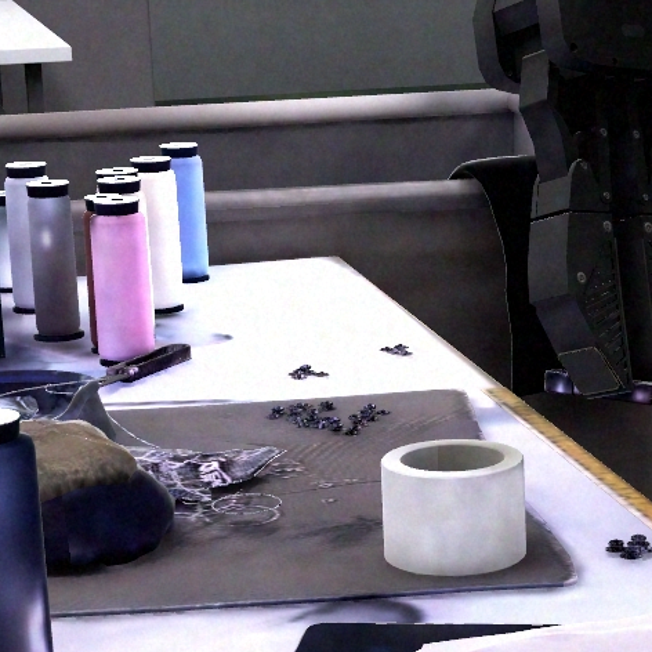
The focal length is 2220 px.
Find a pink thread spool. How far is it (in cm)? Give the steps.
Pixel: (115, 263)
Edge pixels: (94, 283), (149, 279)
Size in pixels = √((149 - 94)² + (283 - 279)²) = 55 px
True size ≈ 3.5 cm
Depth = focal length × true size / size in pixels = 2220 × 3.5 / 55 = 141.3 cm
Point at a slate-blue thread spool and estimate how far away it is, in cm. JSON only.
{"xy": [6, 554], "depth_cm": 85.2}
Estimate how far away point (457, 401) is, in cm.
128.9
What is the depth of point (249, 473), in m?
1.127
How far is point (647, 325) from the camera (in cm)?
93.2
